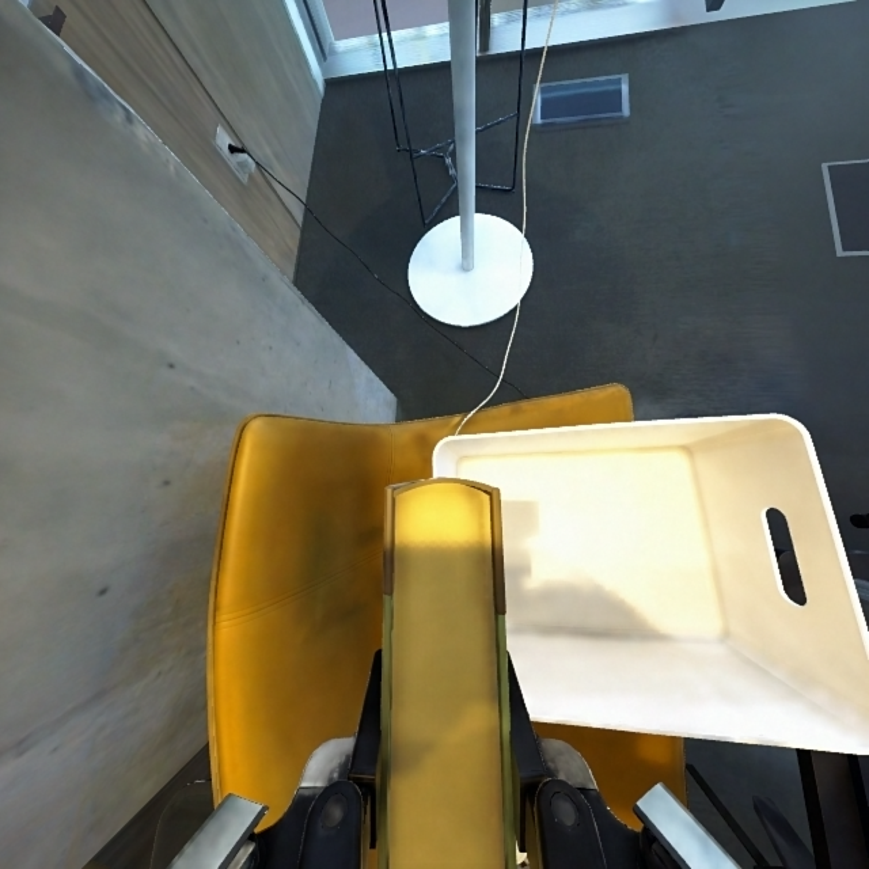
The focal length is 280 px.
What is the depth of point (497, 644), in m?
0.079
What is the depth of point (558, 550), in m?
0.433
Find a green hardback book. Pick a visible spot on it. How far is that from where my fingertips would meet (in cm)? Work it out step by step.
Where the fingertips would meet: pixel (442, 665), depth ≈ 10.4 cm
Green hardback book: pixel (424, 565), depth ≈ 8.4 cm
Forward = object depth - fingertip depth = 8.4 - 10.4 = -2.0 cm
Right of the fingertips ≈ -0.6 cm
Down from the fingertips ≈ -4.8 cm
Straight-line distance = sqrt(forward^2 + right^2 + down^2) = sqrt((-2.0)^2 + (-0.6)^2 + (-4.8)^2) = 5.2 cm
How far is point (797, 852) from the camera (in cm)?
37.9
